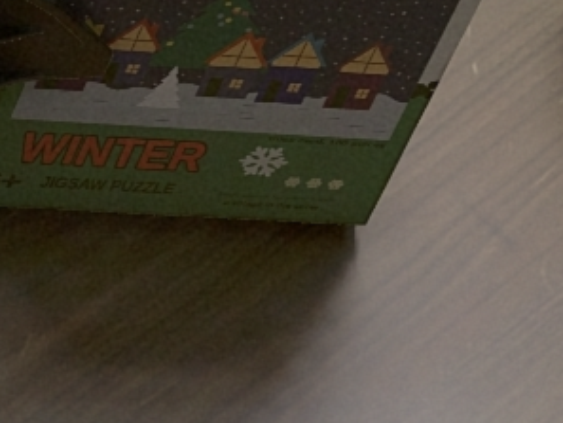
Give me the depth of the surface at (220, 71). Give it in m. A rough figure will do. Format: JSON

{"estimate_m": 1.9}

At what distance from the camera does the surface at (171, 181) appear? Give it in m. A rough figure will do. Format: JSON

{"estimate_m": 1.9}

What is the Euclidean distance between the surface at (503, 372) and the surface at (16, 274)? Give it in m. A rough figure will do. Format: JSON

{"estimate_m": 0.2}

